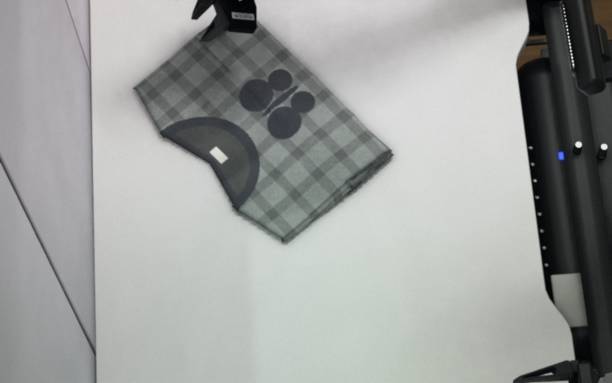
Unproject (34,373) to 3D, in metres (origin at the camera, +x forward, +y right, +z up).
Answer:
(1.684, -0.274, -0.184)

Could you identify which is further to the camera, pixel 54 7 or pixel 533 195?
pixel 533 195

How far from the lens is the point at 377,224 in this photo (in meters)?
2.17

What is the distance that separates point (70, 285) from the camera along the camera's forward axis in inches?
76.79

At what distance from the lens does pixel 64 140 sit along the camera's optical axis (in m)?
2.00

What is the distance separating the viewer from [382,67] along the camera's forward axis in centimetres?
226.5

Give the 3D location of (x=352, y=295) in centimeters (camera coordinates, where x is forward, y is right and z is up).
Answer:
(213.7, 5.9, -13.3)

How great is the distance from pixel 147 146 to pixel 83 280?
244 mm

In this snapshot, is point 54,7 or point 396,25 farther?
point 396,25

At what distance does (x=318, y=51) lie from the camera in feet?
7.48

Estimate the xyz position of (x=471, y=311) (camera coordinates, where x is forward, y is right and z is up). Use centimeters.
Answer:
(212.2, 21.0, -15.2)

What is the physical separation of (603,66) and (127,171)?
2.270 ft

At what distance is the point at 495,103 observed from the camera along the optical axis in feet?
7.34

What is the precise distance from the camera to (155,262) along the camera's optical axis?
2.16 meters

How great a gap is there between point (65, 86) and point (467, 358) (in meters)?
0.60

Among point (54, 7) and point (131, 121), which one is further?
point (131, 121)

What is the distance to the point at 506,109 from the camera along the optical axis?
7.329 feet

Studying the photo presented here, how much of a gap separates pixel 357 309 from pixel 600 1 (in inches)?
48.42

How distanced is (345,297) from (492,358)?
201mm

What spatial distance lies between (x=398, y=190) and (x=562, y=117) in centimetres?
24.7

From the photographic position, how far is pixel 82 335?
2031 millimetres
